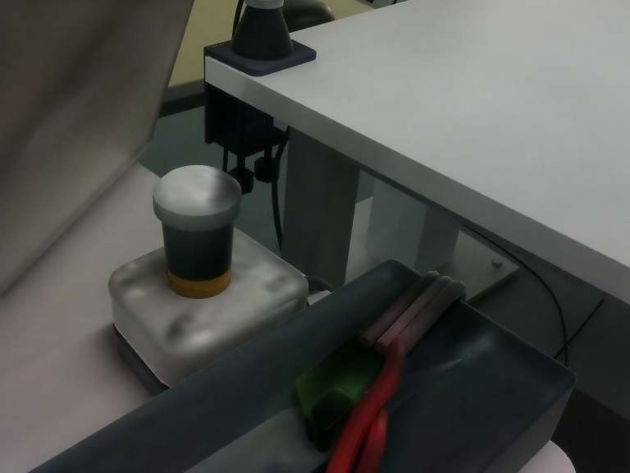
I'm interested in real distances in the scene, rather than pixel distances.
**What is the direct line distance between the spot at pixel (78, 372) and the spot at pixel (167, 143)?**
67.6 in.

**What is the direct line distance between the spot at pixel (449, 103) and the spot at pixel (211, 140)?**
8.6 in.

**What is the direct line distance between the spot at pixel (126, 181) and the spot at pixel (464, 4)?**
18.0 in.

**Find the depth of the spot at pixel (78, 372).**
13.1 in.

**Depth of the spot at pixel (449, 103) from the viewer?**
21.2 in.

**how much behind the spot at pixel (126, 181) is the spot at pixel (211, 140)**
5.9 in.

